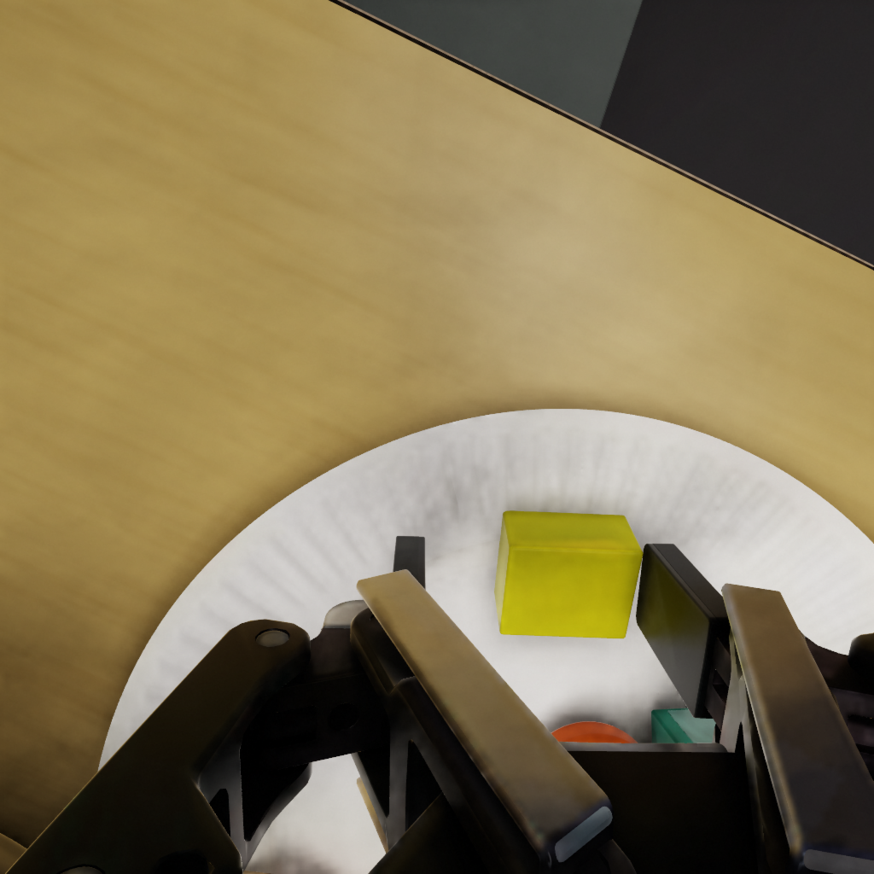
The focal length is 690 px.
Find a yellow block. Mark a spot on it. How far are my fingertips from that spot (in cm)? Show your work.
Where the fingertips would meet: pixel (529, 571), depth ≈ 16.9 cm
Yellow block: pixel (567, 579), depth ≈ 16.3 cm
Forward = object depth − fingertip depth = 16.3 − 16.9 = -0.6 cm
Right of the fingertips ≈ 0.8 cm
Down from the fingertips ≈ 0.1 cm
Total distance = √(forward² + right² + down²) = √((-0.6)² + 0.8² + 0.1²) = 1.0 cm
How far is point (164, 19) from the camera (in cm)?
18.0
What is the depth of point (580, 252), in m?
0.18
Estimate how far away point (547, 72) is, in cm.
29.1
